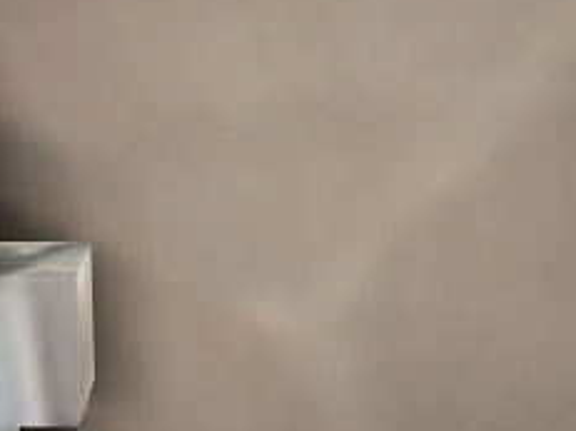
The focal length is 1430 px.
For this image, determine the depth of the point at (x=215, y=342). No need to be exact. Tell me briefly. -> It's about 0.17 m away.
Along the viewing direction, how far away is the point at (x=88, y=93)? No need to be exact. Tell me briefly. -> Looks like 0.16 m.
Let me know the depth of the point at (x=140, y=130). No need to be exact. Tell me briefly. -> Estimated at 0.16 m.
